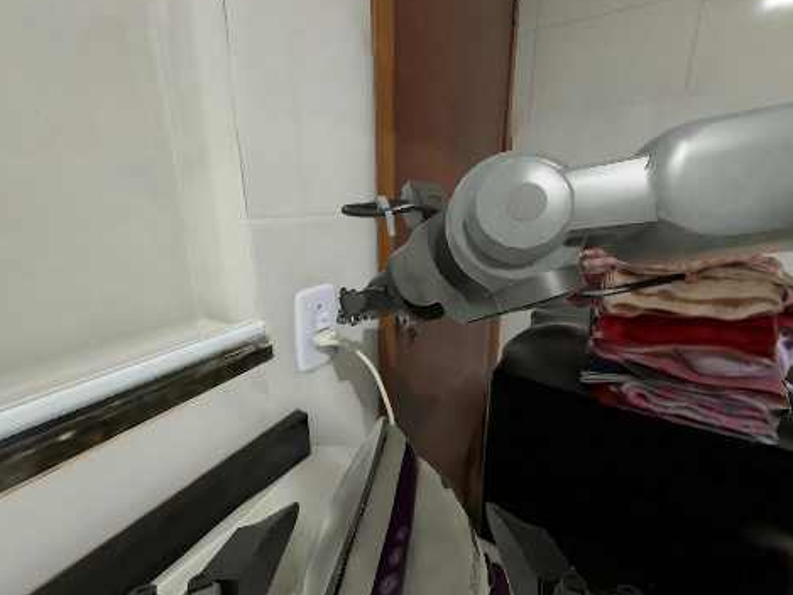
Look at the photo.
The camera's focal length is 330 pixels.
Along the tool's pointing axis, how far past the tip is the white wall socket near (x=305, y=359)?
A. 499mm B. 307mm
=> B. 307mm
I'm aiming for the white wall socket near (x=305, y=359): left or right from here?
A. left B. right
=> A. left
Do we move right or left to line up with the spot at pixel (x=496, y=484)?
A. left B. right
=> B. right
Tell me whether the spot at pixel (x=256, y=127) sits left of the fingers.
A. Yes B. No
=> A. Yes
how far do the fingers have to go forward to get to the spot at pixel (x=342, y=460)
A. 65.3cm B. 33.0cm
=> B. 33.0cm
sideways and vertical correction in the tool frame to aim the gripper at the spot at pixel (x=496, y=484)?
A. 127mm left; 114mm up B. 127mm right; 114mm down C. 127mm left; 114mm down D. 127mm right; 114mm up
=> B. 127mm right; 114mm down
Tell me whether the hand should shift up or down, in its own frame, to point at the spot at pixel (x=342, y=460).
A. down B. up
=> A. down
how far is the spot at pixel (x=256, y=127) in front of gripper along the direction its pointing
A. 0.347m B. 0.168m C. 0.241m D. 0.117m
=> B. 0.168m
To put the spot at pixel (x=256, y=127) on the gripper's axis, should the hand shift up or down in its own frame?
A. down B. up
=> B. up
